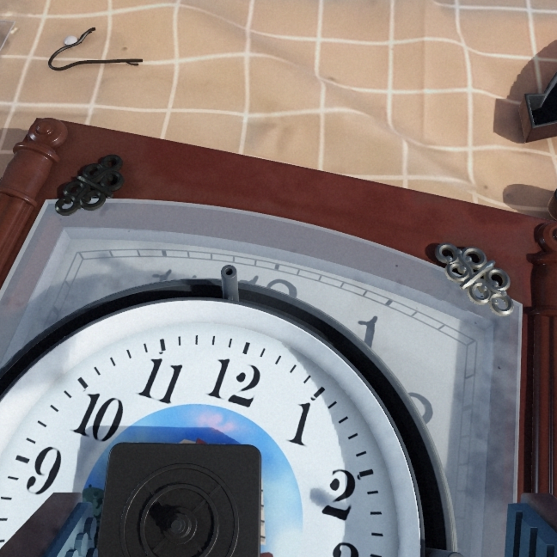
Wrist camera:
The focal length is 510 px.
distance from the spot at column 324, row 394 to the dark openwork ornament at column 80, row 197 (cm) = 15.3
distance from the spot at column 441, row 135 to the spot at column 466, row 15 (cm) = 11.3
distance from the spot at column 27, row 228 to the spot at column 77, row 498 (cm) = 20.3
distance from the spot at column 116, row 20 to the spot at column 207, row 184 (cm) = 18.1
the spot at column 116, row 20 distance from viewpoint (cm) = 36.1
